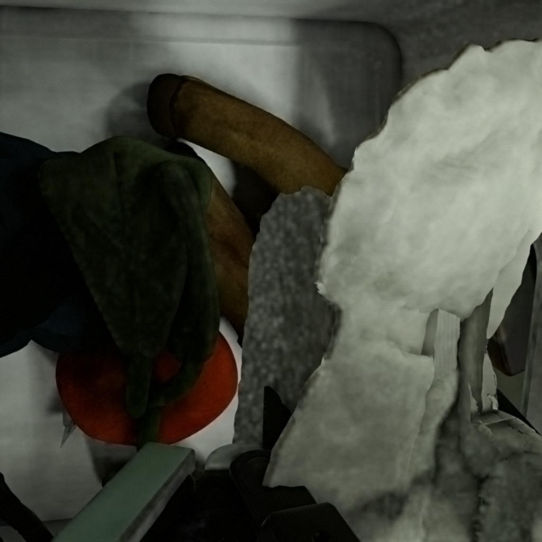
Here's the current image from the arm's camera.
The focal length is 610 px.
what is distance of the spot at x=286, y=202 to the camera
I need it in millimeters. Answer: Approximately 139 millimeters.
what is distance of the spot at x=517, y=508 to the camera
I need it in millimeters. Answer: Approximately 116 millimeters.
what is distance of the spot at x=352, y=284 to the camera
I need it in millimeters. Answer: Approximately 102 millimeters.
what is distance of the red plush toy seen at x=153, y=321 to the camera
I need it in millimeters. Answer: Approximately 222 millimeters.
what is distance of the spot at x=245, y=73 to the camera
I need it in millimeters. Answer: Approximately 296 millimeters.
what is distance of the spot at x=186, y=295 to the camera
I need it in millimeters. Answer: Approximately 225 millimeters.
Estimate the distance that separates the spot at x=422, y=72 and the spot at x=186, y=295. I need it in millimeters. Answer: Somewhere around 161 millimeters.
I want to know how far the spot at x=422, y=72 is from the camera. I need it in millimeters. Answer: About 291 millimeters.
